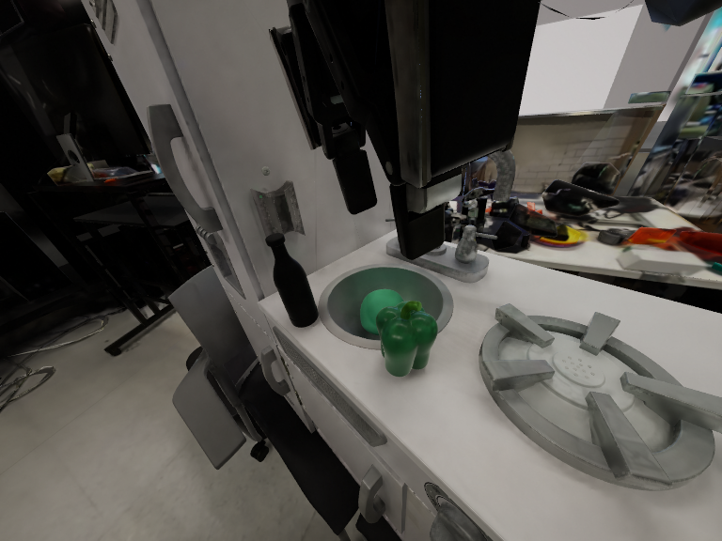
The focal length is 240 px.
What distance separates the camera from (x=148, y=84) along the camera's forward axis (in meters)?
0.24

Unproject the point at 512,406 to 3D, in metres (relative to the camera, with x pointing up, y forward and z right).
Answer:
(-0.096, 0.165, 0.107)

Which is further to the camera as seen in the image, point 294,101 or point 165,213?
point 165,213

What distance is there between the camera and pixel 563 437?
0.483 ft

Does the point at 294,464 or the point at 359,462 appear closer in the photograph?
the point at 359,462

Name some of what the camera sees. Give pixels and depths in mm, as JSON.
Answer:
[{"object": "green pepper", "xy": [414, 324], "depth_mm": 178}, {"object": "tap knob", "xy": [462, 253], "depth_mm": 311}, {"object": "black bottle", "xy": [292, 276], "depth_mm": 225}, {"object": "white cabinet", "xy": [129, 56], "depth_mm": 246}, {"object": "tap spout", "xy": [505, 185], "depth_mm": 295}]

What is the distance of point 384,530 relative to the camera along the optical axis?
16.61 inches

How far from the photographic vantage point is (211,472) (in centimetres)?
88.8

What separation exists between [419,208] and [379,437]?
7.62 inches

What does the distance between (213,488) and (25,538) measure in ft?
1.97

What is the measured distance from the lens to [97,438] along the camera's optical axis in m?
1.03

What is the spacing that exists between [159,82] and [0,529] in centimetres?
161.3

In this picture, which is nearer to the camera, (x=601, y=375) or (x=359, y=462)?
(x=601, y=375)

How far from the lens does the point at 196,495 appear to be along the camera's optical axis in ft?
2.75

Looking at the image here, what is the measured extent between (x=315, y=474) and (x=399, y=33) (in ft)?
2.17

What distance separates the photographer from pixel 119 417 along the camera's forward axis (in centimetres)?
109.6

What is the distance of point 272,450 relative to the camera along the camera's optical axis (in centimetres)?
93.2

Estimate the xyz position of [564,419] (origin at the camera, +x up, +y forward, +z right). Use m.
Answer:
(-0.100, 0.158, 0.137)
